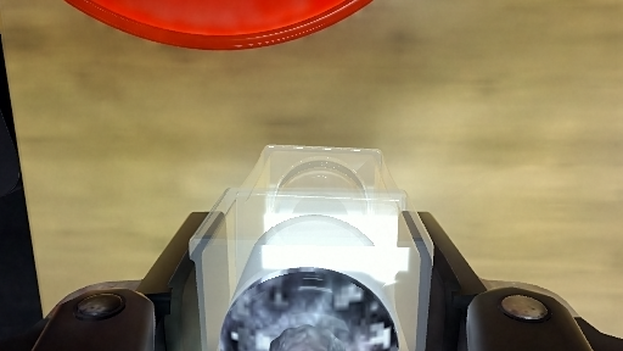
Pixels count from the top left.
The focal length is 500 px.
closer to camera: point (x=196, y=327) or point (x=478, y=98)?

Point (x=196, y=327).

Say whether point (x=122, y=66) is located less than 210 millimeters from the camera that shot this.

Yep.

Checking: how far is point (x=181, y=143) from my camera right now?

162 millimeters.

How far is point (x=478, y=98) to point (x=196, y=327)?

116 millimeters.

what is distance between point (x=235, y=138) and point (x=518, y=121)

90 millimeters.

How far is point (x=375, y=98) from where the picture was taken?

157 millimeters.

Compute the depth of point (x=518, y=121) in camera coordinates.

158 millimeters.

